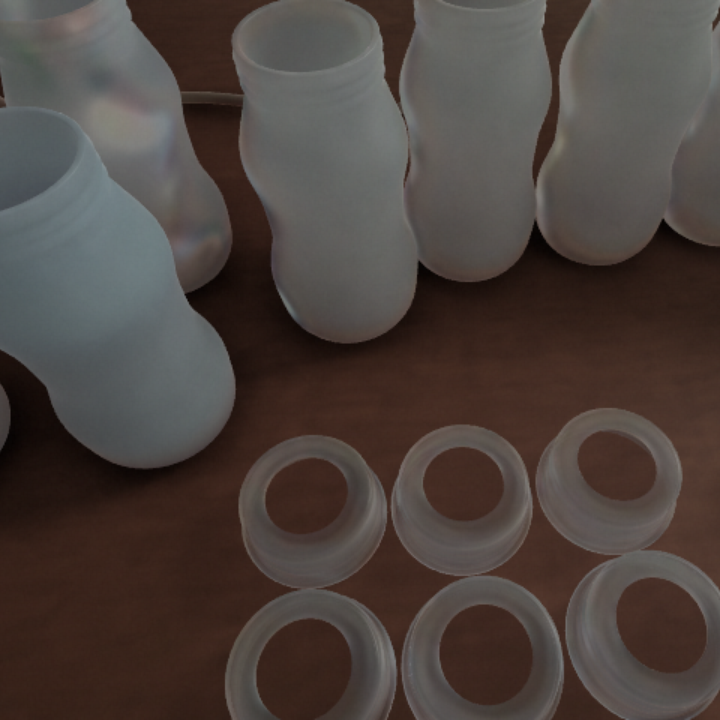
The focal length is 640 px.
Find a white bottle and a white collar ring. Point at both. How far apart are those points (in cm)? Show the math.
White bottle: at (651, 51), depth: about 18.9 cm
White collar ring: at (602, 651), depth: about 16.2 cm
Gap in the image plane: about 16.6 cm
Depth gap = 18.9 - 16.2 = 2.7 cm
Distance = sqrt(gap in the image plane^2 + depth gap^2) = sqrt(16.6^2 + 2.7^2) = 16.8 cm
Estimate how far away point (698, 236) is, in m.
0.263
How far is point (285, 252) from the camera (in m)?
0.206
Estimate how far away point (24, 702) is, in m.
0.170
